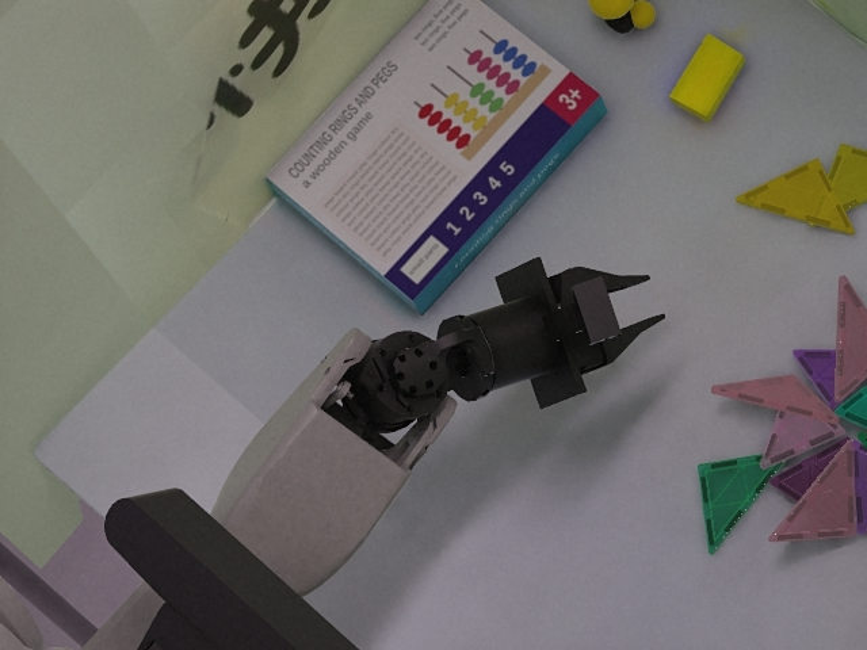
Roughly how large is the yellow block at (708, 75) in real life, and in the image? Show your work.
True size ~ 6.1 cm
Edges: (688, 110), (727, 46)
Apparent size = sqrt((727 - 688)**2 + (110 - 46)**2) = 75 px
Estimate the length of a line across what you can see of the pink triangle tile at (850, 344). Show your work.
True size ~ 8.4 cm
Edges: (850, 284), (850, 391)
Apparent size = 391 - 284 = 107 px
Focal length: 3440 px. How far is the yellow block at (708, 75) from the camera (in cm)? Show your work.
Depth = focal length * true size / apparent size = 3440 * 6.1 / 75 = 279.8 cm
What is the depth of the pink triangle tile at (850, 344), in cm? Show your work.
Depth = focal length * true size / apparent size = 3440 * 8.4 / 107 = 270.1 cm
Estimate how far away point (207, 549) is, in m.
1.838
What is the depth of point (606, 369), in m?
2.653
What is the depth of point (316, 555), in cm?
240.1
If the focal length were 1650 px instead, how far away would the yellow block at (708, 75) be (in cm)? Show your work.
Depth = focal length * true size / apparent size = 1650 * 6.1 / 75 = 134.2 cm
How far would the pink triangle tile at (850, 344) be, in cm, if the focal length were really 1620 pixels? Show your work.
Depth = focal length * true size / apparent size = 1620 * 8.4 / 107 = 127.2 cm
